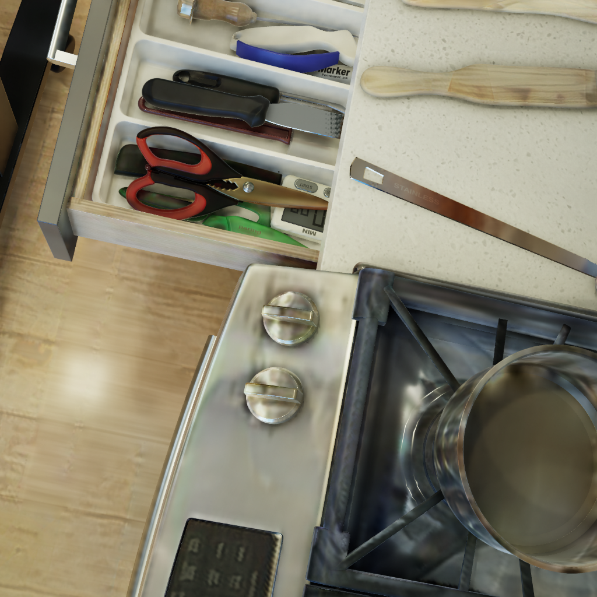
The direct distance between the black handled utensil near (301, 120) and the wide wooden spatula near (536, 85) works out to 24.5 cm.
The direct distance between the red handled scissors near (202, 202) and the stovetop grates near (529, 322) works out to 36.1 cm.
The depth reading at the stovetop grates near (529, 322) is 89.3 cm.
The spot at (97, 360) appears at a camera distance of 177.8 cm.
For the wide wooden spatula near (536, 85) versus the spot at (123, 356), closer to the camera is the wide wooden spatula near (536, 85).
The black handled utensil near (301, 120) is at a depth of 107.2 cm.
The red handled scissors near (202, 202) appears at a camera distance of 105.0 cm.
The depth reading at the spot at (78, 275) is 180.1 cm.
